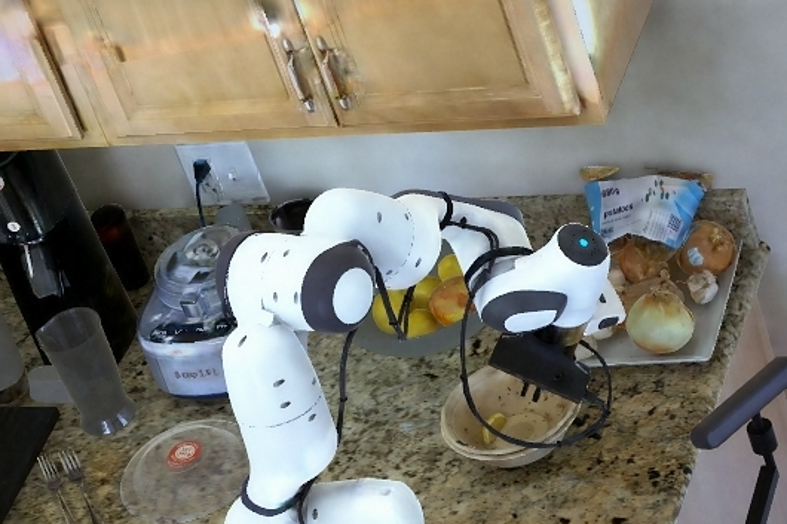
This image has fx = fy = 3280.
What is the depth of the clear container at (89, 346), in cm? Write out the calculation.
True span ≈ 20.0 cm
Opposite edges: (60, 313), (119, 430)
Span in pixels = √((119 − 60)² + (430 − 313)²) = 131 px
Depth = focal length × true span / span in pixels = 3280 × 20.0 / 131 = 500.8 cm
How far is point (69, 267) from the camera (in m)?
4.998
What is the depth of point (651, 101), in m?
4.747
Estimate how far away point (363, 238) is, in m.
3.956
